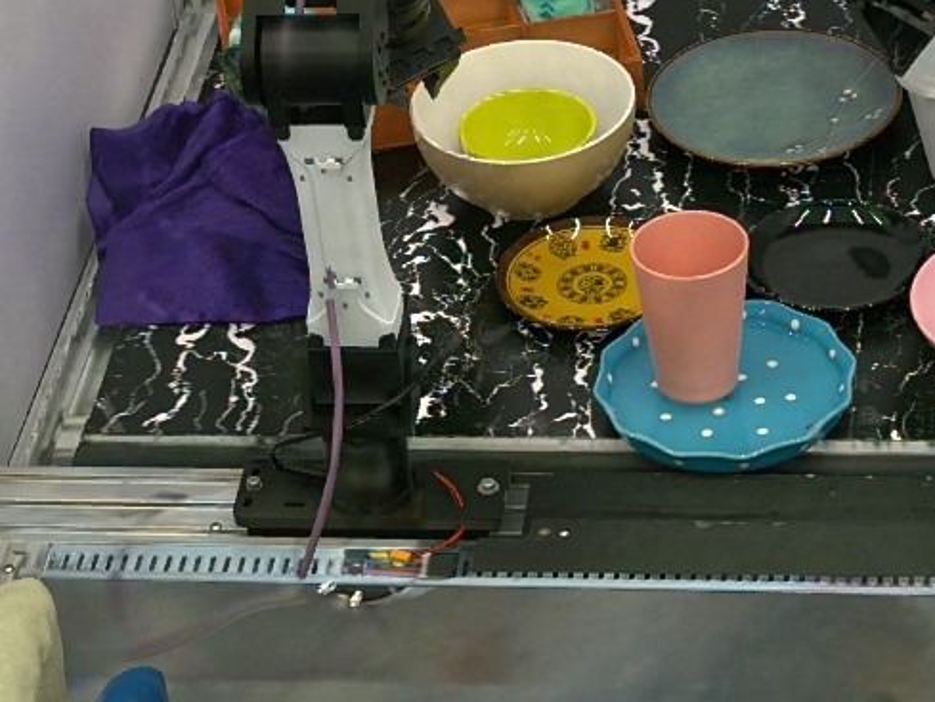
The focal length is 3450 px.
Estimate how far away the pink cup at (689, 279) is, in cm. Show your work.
Actual size ≈ 14.5 cm
Opposite edges: (689, 210), (689, 403)
Apparent size = 403 - 210 = 193 px
Distance = focal length * actual size / apparent size = 3450 * 14.5 / 193 = 259.2 cm
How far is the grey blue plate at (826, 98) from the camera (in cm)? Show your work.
Actual size ≈ 21.5 cm
Opposite edges: (646, 98), (902, 98)
Apparent size = 902 - 646 = 256 px
Distance = focal length * actual size / apparent size = 3450 * 21.5 / 256 = 289.7 cm
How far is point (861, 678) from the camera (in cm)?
235.9
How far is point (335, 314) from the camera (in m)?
2.416
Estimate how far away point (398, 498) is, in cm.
251.7
